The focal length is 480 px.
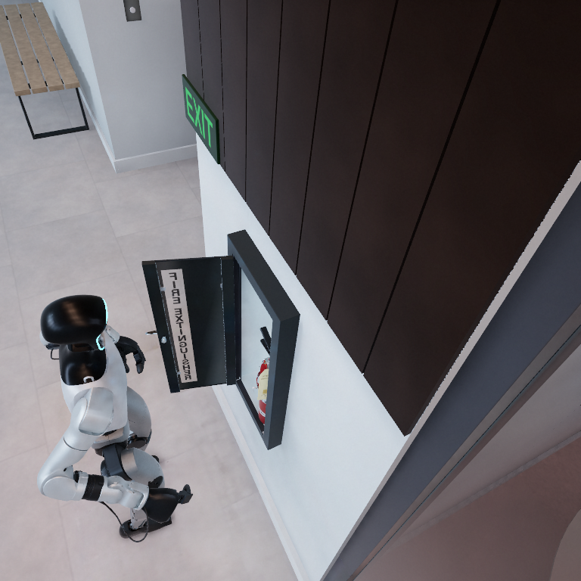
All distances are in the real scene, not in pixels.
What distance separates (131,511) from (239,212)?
1.262m

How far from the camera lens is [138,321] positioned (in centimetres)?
261.4

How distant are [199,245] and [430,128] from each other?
8.669 ft

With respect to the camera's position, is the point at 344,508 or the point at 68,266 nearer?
the point at 344,508

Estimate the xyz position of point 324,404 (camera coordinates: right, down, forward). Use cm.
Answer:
(7.7, 25.3, 106.3)

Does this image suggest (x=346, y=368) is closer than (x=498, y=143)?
No

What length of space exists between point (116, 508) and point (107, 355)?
3.676ft

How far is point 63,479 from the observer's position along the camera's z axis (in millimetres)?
1114

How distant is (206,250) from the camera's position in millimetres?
1653

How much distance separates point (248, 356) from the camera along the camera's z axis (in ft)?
5.191

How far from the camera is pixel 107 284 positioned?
9.070ft

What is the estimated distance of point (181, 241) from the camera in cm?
304.3

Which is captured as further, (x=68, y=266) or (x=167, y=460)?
(x=68, y=266)

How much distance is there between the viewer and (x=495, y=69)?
1.331 ft

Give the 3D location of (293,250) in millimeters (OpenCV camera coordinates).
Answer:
(7, -77, 924)

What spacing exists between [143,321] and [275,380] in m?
1.613

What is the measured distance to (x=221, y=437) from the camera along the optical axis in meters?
2.219
